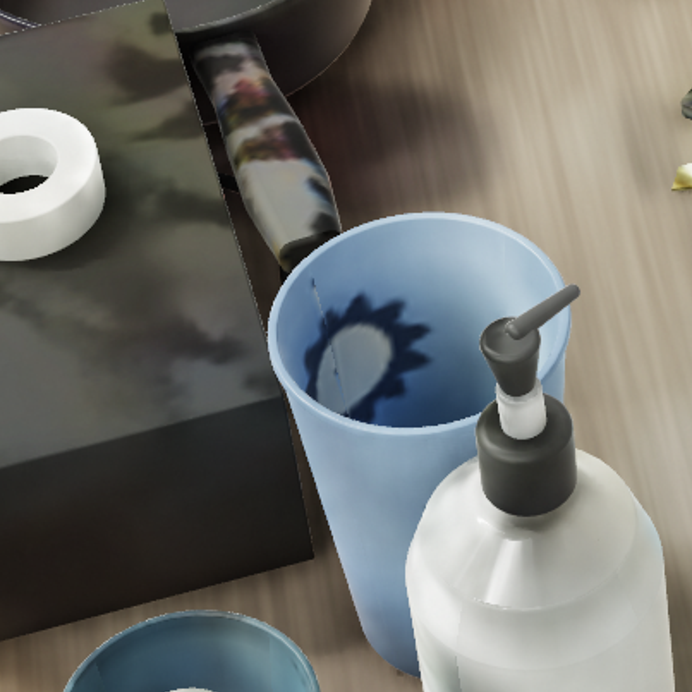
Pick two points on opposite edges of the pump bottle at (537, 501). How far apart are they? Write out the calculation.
Actual size: about 5.7 cm
Endpoints: (424, 512), (631, 493)
Apparent size = sqrt((631 - 424)^2 + (512 - 493)^2) = 208 px
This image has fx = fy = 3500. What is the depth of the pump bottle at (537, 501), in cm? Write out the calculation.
Depth = focal length * actual size / apparent size = 3500 * 5.7 / 208 = 95.9 cm
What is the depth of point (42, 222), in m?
1.096
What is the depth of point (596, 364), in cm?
115.2
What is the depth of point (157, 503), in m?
1.069
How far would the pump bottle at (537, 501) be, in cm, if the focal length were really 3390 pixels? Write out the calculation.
Depth = focal length * actual size / apparent size = 3390 * 5.7 / 208 = 92.9 cm
